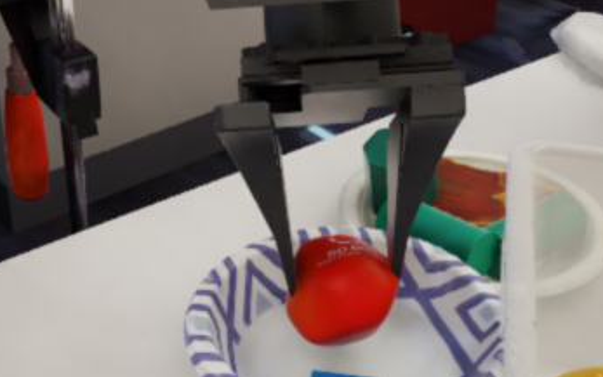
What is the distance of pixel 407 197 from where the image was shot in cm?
42.3

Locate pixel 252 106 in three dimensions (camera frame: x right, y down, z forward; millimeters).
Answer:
(-18, -30, 374)

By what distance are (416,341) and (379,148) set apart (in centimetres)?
12.1

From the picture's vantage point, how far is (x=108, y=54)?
1.840 meters

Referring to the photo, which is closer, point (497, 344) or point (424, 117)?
point (424, 117)

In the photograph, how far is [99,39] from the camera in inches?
71.33

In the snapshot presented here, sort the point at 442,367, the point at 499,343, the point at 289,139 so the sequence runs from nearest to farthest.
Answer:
the point at 499,343 < the point at 442,367 < the point at 289,139

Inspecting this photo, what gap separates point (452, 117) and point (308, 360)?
6.31 inches

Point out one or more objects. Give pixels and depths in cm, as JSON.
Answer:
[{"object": "red ball", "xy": [343, 271], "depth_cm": 44.4}]

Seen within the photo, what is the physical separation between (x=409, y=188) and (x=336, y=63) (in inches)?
2.84

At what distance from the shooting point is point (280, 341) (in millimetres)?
490

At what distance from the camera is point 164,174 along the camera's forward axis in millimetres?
2066

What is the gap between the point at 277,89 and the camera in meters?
0.414

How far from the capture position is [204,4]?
1954 mm

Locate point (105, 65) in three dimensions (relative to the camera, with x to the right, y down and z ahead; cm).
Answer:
(-36.3, -22.8, 184.5)

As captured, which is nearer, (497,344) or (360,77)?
(360,77)

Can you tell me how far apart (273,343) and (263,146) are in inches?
5.22

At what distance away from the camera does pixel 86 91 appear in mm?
530
